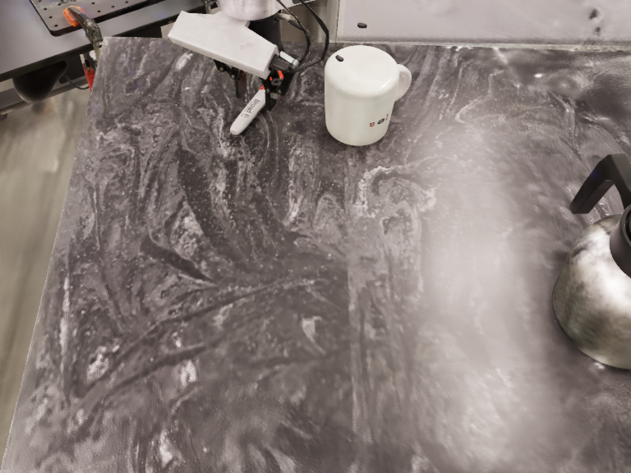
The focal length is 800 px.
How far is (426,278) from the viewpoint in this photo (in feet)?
3.236

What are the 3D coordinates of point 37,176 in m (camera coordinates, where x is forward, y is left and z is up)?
(2.337, 0.814, 0.177)

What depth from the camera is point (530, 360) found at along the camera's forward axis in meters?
0.922

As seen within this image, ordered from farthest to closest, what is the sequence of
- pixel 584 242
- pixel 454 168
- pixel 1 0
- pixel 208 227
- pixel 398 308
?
pixel 1 0, pixel 454 168, pixel 208 227, pixel 398 308, pixel 584 242

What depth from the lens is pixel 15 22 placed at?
1.358 m

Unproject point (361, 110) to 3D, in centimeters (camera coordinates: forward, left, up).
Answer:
(105.4, -6.1, 16.7)

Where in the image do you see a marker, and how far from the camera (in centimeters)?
[252,113], 113.2 centimeters

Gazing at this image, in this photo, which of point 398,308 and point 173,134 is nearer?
point 398,308

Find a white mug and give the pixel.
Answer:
(353,80)

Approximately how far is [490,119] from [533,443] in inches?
19.43

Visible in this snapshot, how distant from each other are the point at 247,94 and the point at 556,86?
46.6 centimetres

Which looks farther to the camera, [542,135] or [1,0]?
[1,0]

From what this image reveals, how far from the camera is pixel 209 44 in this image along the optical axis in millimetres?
954

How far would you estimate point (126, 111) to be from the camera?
1145 millimetres

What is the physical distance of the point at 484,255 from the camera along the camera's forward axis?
101.1 cm

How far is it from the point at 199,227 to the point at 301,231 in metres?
0.132

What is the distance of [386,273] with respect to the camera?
0.989 metres

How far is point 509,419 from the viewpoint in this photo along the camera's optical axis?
0.877 m

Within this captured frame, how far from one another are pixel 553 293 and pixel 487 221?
0.446ft
